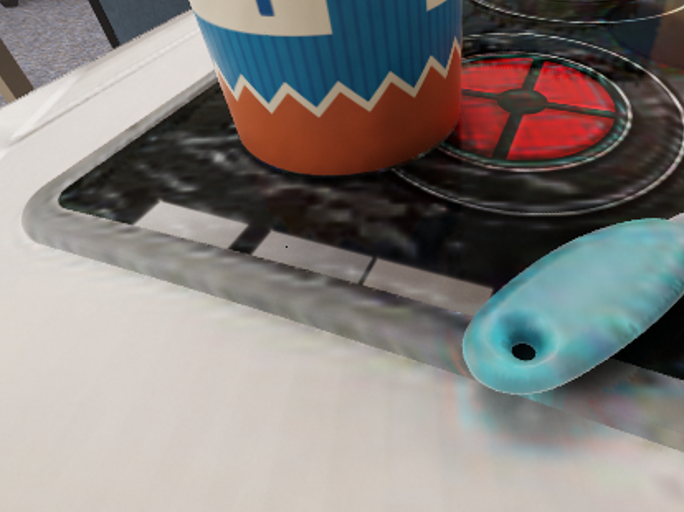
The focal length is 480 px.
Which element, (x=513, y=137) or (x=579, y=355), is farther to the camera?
(x=513, y=137)

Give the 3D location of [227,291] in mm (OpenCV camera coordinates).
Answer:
(-20, 6, 102)

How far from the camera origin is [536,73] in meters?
0.134

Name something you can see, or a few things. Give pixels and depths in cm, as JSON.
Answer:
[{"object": "spatula", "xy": [597, 288], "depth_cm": 7.1}]

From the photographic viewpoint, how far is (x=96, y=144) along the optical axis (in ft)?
0.491

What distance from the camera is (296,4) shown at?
84mm

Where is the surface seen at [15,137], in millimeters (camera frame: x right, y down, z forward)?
(-91, -36, 158)

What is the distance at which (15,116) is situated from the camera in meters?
0.167

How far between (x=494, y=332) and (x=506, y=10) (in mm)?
150

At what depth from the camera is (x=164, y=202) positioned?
121 mm

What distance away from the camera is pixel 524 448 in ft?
0.241

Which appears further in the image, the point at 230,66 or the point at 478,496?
the point at 230,66

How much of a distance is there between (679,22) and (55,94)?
219mm

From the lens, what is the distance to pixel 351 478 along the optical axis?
7.7 centimetres

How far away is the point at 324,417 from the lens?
0.084 meters

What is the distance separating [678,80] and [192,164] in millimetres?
141

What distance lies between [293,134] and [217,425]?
5.8cm

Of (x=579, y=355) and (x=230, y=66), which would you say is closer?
(x=579, y=355)
